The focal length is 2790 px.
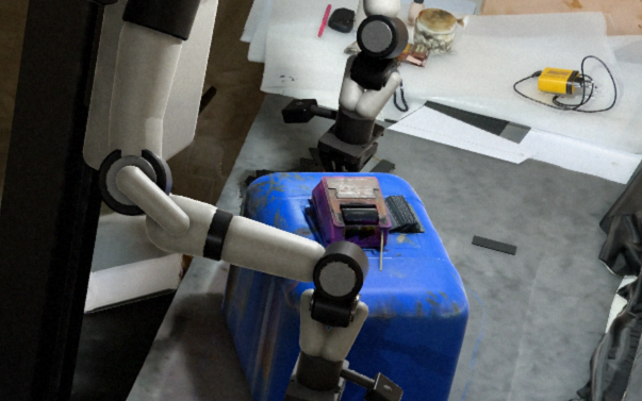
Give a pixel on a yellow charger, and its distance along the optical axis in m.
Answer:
(568,79), 4.585 m

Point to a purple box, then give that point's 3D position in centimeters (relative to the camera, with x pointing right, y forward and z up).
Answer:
(340,214), at (2.6, 373.3, -1.8)

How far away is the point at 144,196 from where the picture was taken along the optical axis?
3464 millimetres

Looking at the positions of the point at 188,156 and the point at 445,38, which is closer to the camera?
the point at 445,38

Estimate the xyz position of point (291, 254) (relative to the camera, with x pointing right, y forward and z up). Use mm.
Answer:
(-37, 3479, -68)

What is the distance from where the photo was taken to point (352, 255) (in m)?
3.476

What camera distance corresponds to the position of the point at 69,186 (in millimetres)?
3941

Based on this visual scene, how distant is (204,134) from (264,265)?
7.244 feet

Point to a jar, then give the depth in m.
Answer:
(439, 23), 4.635 m

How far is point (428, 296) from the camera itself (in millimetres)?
3690

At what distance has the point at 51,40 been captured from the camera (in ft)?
12.587

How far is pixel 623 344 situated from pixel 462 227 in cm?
37.6

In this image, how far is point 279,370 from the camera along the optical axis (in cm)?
371.8

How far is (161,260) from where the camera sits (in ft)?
16.818

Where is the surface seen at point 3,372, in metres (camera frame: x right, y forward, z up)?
(-0.472, 4.150, -0.256)

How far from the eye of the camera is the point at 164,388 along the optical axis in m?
3.806

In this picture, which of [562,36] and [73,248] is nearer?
[73,248]

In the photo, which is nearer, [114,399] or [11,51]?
[114,399]

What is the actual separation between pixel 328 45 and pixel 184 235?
46.73 inches

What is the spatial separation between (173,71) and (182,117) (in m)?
0.365

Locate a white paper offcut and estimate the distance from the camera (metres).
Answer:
(433, 124), 4.508 metres
